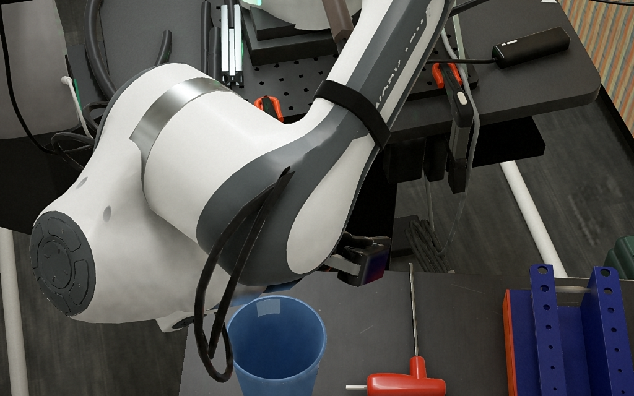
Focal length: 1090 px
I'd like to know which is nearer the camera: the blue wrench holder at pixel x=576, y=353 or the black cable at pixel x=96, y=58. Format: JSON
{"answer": "blue wrench holder"}
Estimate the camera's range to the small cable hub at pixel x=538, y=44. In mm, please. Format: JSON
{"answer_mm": 1388}
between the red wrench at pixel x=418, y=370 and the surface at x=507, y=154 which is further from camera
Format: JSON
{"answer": "surface at x=507, y=154"}
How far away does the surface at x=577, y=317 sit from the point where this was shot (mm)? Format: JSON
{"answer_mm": 1156}
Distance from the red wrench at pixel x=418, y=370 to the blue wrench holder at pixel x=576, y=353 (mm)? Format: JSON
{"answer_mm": 169}
